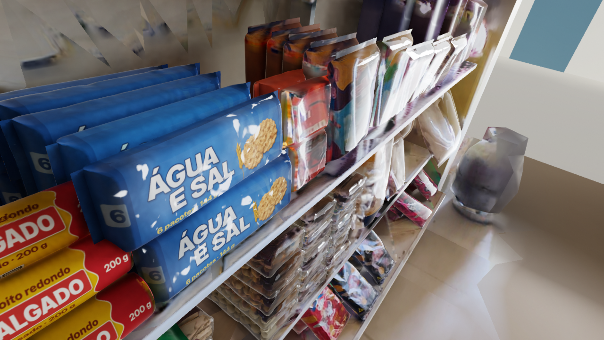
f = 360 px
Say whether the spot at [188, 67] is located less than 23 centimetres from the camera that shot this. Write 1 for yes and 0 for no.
0
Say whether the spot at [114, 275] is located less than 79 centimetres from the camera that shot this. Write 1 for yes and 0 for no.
1
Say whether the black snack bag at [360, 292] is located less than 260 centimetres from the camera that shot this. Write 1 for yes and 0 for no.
1
